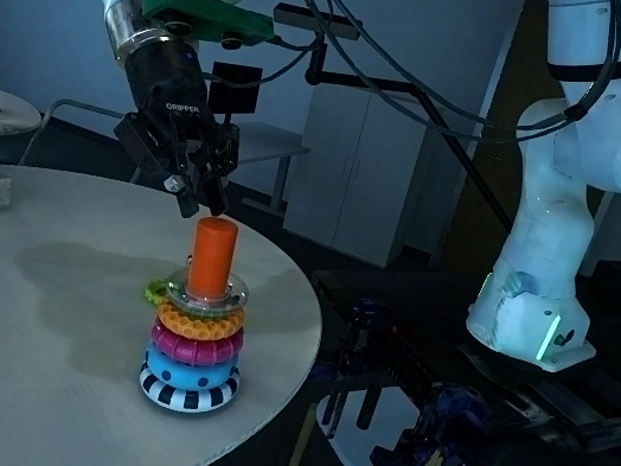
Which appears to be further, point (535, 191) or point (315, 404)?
point (315, 404)

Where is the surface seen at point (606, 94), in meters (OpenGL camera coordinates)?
(0.377, 0.177, -0.654)

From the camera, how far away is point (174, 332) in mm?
516

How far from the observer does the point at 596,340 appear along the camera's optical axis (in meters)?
1.08

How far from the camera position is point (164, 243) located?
0.91 meters

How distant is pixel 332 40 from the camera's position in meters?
0.46

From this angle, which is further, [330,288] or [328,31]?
[330,288]

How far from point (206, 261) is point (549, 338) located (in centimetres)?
55.0

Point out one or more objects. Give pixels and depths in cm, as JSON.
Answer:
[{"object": "orange ring", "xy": [183, 324], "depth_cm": 51.0}, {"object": "clear ring", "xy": [206, 307], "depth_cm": 50.0}, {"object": "magenta ring", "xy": [211, 350], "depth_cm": 51.8}, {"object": "blue ring", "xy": [159, 365], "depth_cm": 52.4}]

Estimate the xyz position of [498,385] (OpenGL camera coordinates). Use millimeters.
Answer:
(288, -235, -798)

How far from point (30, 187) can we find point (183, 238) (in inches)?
13.15

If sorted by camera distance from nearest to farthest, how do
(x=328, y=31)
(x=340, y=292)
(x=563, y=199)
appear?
1. (x=328, y=31)
2. (x=563, y=199)
3. (x=340, y=292)

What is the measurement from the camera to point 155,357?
1.737 feet

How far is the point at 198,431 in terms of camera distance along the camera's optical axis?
0.52 meters

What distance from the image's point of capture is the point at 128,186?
1.15 metres

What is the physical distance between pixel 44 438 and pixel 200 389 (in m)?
0.14

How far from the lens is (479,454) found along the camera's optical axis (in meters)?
0.66

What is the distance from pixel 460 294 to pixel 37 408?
86.7 centimetres
